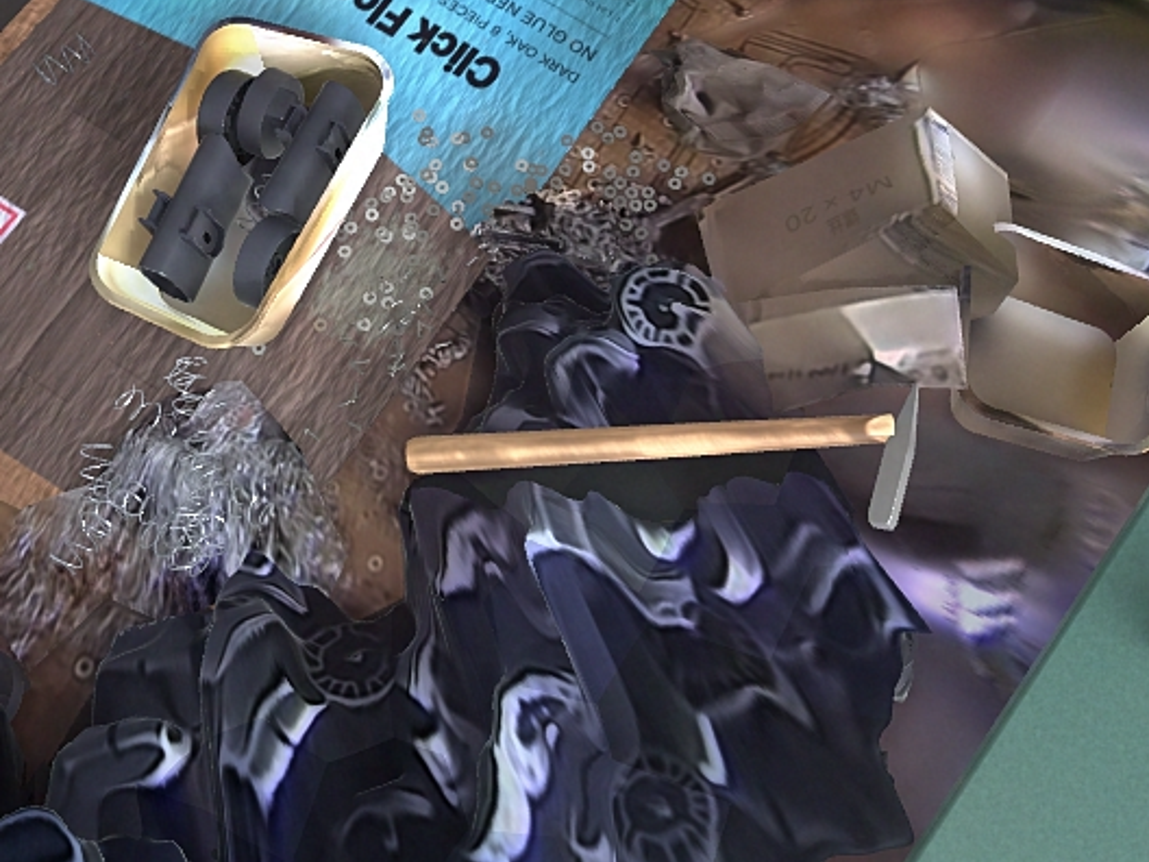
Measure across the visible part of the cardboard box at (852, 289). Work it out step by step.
Real size ≈ 19.5 cm
Opposite edges: (752, 335), (1011, 218)
Size in the image = √((1011 − 752)² + (335 − 218)²) = 284 px
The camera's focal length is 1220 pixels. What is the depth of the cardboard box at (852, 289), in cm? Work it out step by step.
Distance from the camera = focal length × real size ÷ size in the image = 1220 × 19.5 ÷ 284 = 83.8 cm
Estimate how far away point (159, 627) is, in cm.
78.5
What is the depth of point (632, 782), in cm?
73.5
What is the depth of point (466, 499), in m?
0.757
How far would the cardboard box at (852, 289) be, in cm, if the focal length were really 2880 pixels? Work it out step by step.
Distance from the camera = focal length × real size ÷ size in the image = 2880 × 19.5 ÷ 284 = 197.7 cm
